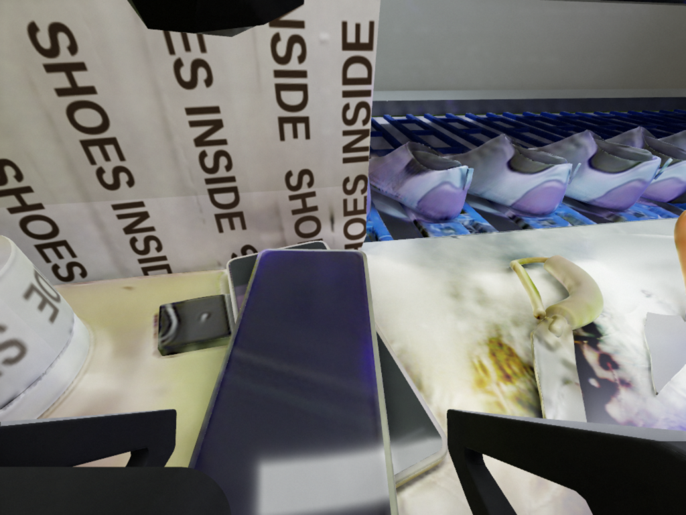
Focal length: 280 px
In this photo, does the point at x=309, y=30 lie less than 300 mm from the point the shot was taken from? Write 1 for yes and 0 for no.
1
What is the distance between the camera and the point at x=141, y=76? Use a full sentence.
The depth of the point at x=141, y=76 is 167 mm.
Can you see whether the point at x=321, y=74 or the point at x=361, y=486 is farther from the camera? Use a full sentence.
Of the point at x=321, y=74 and the point at x=361, y=486, the more remote from the camera is the point at x=321, y=74.
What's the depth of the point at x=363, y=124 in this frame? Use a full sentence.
From where the picture was taken, the point at x=363, y=124 is about 206 mm away.
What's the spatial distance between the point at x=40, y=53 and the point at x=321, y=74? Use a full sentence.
The 3D distance between the point at x=40, y=53 and the point at x=321, y=74 comes to 153 mm.
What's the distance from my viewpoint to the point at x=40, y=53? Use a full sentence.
The distance from the camera to the point at x=40, y=53 comes out to 155 mm.
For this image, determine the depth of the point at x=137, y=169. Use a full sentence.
Relative to the camera, the point at x=137, y=169 sits at a depth of 190 mm.
